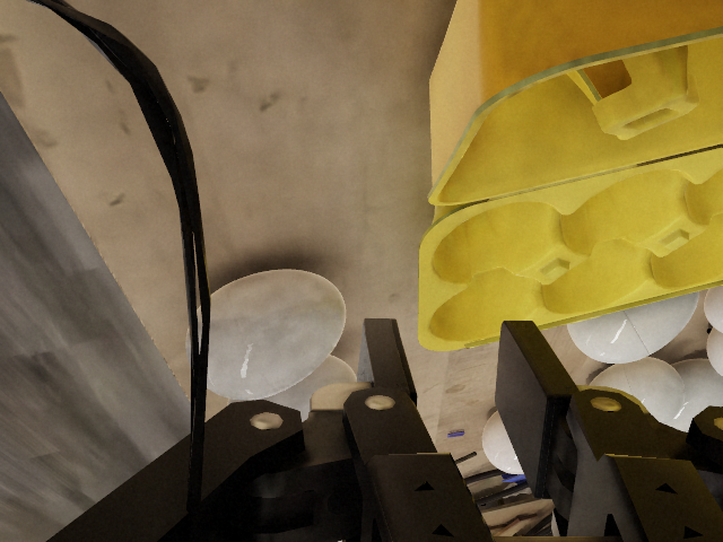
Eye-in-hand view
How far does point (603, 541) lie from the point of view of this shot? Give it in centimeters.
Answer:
9.9
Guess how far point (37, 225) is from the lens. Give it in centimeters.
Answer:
165.8
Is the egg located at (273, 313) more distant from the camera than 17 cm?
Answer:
Yes.
